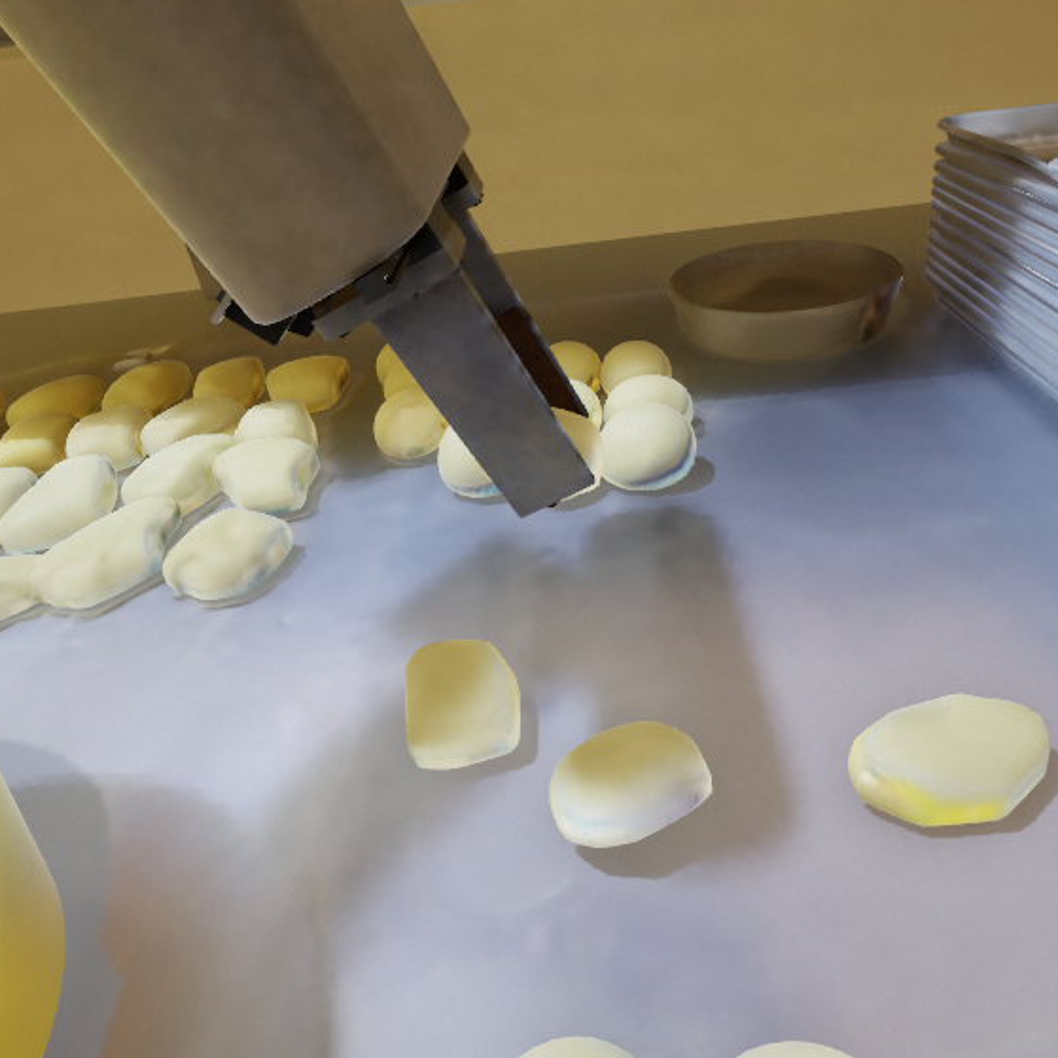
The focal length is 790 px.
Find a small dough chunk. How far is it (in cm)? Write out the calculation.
Position in the image: (455, 716)
Edges: (462, 640), (462, 766)
Size in pixels = 766 - 640 = 126 px
True size: about 4.2 cm
Depth = focal length * true size / size in pixels = 790 * 4.2 / 126 = 26.3 cm
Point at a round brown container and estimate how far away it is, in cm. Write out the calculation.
Position in the image: (712, 303)
Edges: (671, 300), (893, 300)
Size in pixels = 893 - 671 = 222 px
True size: about 13.4 cm
Depth = focal length * true size / size in pixels = 790 * 13.4 / 222 = 47.7 cm
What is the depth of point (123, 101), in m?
0.135
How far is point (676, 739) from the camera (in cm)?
21.6
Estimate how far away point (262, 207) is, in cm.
14.5
